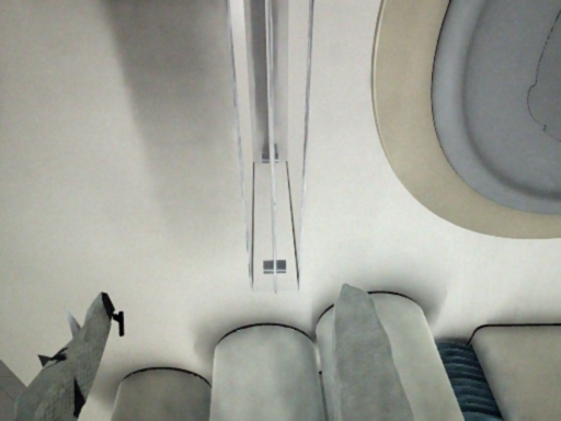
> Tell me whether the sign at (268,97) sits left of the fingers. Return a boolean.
False
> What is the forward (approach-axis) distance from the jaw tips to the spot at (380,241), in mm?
145 millimetres.
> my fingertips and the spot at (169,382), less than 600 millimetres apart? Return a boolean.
True
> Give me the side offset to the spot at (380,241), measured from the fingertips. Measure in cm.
Right: 9.5 centimetres.
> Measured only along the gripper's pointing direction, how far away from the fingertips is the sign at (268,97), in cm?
4.0 centimetres.
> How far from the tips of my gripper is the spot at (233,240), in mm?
188 millimetres.
